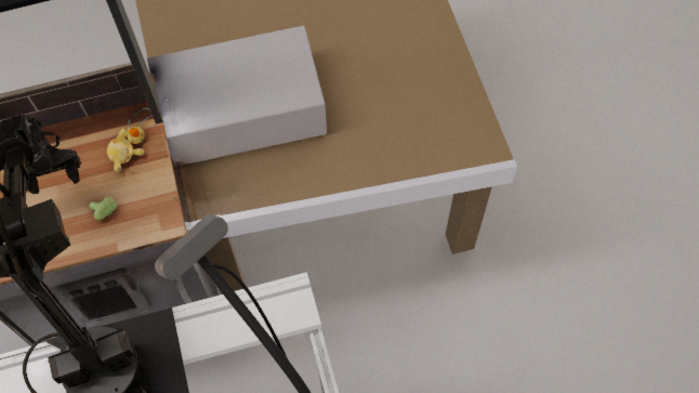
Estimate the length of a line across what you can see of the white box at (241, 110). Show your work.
True span ≈ 18.9 cm
Edge pixels: (227, 41), (250, 150)
Apparent span = √((250 − 227)² + (150 − 41)²) = 111 px
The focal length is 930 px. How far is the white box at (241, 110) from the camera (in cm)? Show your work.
Distance from the camera = focal length × true span ÷ apparent span = 930 × 18.9 ÷ 111 = 158.4 cm
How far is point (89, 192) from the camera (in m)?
1.44
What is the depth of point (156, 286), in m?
1.59
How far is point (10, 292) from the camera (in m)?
1.47
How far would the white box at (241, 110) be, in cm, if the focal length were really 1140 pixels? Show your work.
Distance from the camera = focal length × true span ÷ apparent span = 1140 × 18.9 ÷ 111 = 194.1 cm
